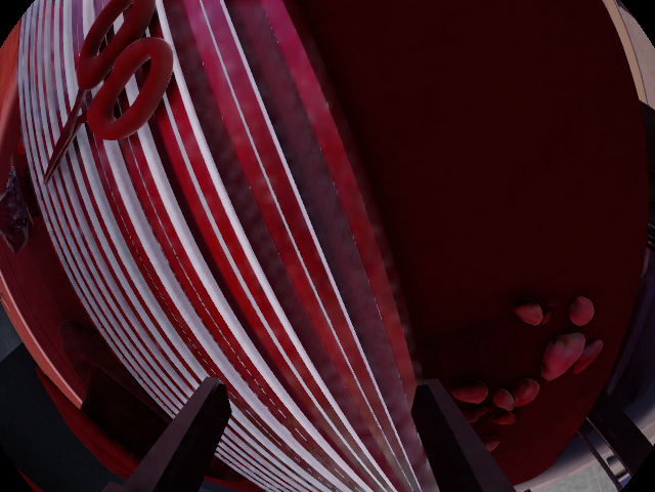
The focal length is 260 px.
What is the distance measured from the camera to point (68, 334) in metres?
0.257

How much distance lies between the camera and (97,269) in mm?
124

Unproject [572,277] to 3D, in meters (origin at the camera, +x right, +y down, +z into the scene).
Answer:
(0.157, 0.020, 0.116)

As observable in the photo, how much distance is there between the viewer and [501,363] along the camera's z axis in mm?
150

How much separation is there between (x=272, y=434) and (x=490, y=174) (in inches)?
7.93

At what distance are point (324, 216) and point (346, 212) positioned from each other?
1.7 centimetres

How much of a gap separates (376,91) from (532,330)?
176 mm

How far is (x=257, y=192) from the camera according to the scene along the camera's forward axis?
7.9cm

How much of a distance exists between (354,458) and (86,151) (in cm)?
26.2

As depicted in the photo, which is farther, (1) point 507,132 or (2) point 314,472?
(2) point 314,472

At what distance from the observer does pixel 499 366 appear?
0.495ft

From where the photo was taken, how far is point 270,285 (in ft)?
0.355

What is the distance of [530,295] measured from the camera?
4.98 inches

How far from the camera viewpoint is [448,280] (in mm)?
133

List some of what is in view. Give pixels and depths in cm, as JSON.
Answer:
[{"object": "red handled scissors", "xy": [89, 73], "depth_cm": 6.1}, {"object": "long ribbed slab", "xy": [212, 133], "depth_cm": 8.7}]

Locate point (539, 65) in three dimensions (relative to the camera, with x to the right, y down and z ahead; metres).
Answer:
(0.106, -0.090, 0.079)

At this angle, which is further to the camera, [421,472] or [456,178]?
[421,472]

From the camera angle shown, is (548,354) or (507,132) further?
(548,354)
